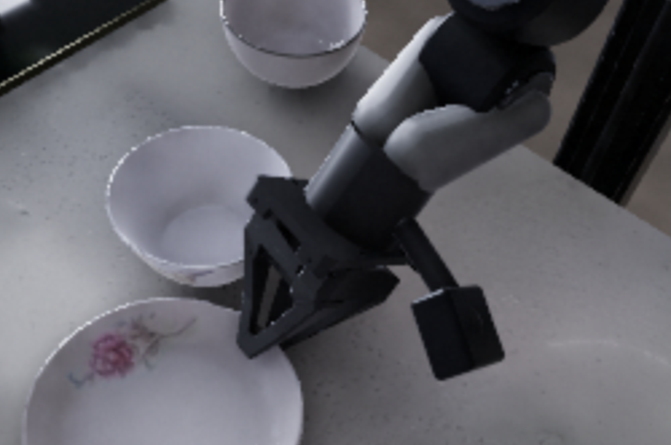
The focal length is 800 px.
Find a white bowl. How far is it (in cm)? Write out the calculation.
Position in the image: (304, 25)
Edges: (222, 25), (365, 25)
Size in the image = 365 - 222 = 143 px
Real size: about 11.2 cm
Depth = focal length * real size / size in the image = 800 * 11.2 / 143 = 62.7 cm
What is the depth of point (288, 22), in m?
0.654
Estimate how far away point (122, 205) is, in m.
0.495
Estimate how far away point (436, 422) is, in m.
0.484
